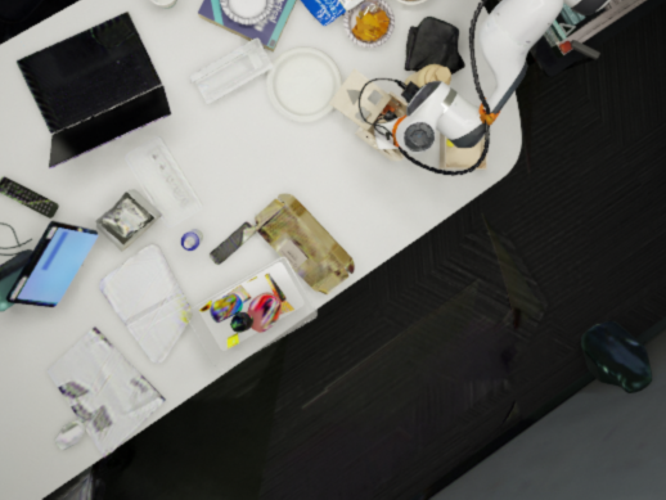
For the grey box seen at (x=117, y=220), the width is 0.15 meters.
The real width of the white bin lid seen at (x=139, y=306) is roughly 0.19 meters.
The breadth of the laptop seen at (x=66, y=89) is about 0.35 meters.
